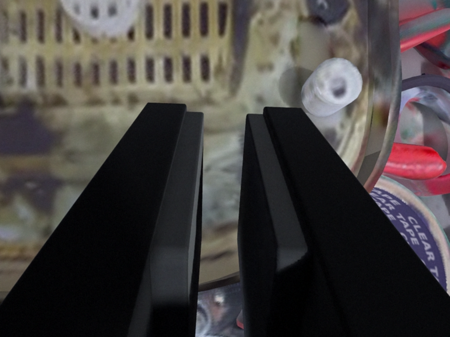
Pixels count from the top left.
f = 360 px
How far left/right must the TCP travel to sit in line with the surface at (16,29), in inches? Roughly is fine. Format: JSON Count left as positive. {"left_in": 3}
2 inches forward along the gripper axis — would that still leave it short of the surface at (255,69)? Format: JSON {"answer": true}
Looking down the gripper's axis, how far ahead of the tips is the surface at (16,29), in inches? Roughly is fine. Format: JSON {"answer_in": 3}
